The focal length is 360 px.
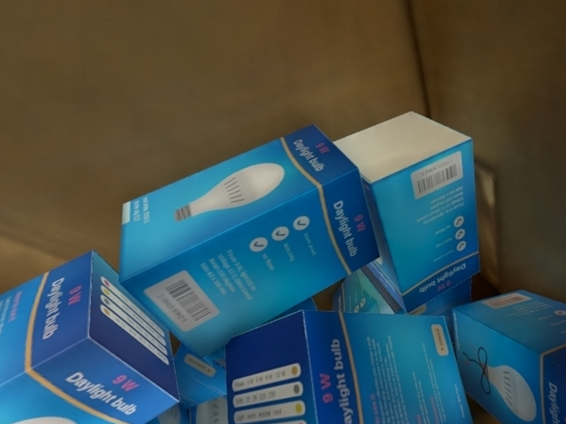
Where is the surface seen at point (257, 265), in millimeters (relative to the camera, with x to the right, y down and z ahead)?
(-8, 26, 176)

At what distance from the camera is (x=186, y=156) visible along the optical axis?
235 mm

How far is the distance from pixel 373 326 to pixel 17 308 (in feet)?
0.525

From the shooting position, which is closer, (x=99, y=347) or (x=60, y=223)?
(x=99, y=347)

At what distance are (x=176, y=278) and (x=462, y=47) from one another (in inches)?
7.36

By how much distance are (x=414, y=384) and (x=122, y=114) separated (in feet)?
0.668

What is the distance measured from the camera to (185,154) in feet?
0.769

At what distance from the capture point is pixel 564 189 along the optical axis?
0.533 feet

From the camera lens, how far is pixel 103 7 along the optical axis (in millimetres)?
185

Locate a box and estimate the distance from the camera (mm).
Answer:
[309, 194], 165 mm

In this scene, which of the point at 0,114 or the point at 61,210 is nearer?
the point at 0,114

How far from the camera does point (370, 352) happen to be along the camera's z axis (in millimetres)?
162

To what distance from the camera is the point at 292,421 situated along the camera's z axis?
14.4cm

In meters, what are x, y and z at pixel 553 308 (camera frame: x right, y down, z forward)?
(0.182, 0.065, 0.198)

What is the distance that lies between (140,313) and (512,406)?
0.219 m

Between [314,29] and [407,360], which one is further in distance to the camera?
[314,29]

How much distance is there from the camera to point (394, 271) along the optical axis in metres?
0.200

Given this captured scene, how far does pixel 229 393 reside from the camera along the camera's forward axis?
18.5 cm
